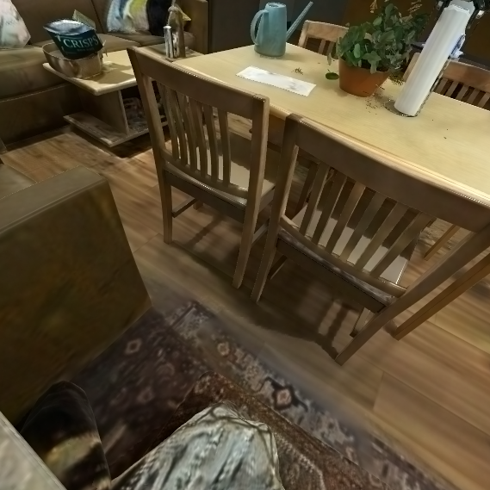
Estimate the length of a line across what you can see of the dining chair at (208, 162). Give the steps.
Real span ≈ 53.0 cm
Edge pixels: (156, 172), (272, 150)
Span in pixels = √((272 - 156)² + (172 - 150)²) = 118 px
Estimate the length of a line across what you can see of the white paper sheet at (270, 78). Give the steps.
Real span ≈ 27.4 cm
Edge pixels: (243, 70), (310, 90)
Span in pixels = √((310 - 243)² + (90 - 70)²) = 70 px
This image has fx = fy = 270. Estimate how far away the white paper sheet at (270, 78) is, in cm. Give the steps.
Distance = focal length · real span / span in pixels = 270 · 27.4 / 70 = 105.7 cm
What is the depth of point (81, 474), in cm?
60.4
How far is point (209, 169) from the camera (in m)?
1.10
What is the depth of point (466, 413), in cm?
103.8
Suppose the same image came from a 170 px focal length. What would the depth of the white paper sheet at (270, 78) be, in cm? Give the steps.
Distance = focal length · real span / span in pixels = 170 · 27.4 / 70 = 66.5 cm
